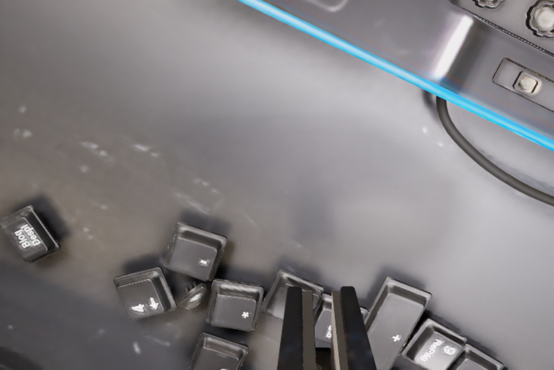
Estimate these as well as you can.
Report the distance the black keyboard cord at (447,122) lies ahead of the fingertips along the gripper's heading. (Unit: centimeters) 2.7 cm
What's the spacing between the jaw tips and the scroll lock keycap at (21,231), in centimeters? 10.5 cm
How far forward until the jaws are level with the asterisk keycap at (243,314), in centimeters? 3.2 cm
What planar move lines the claw up with the black keyboard cord at (447,122), no forward motion, in centimeters? Right 3.9 cm and up 5.6 cm
The asterisk keycap at (243,314), left or right of the fingertips, and how much, in centimeters? Left 2.5 cm
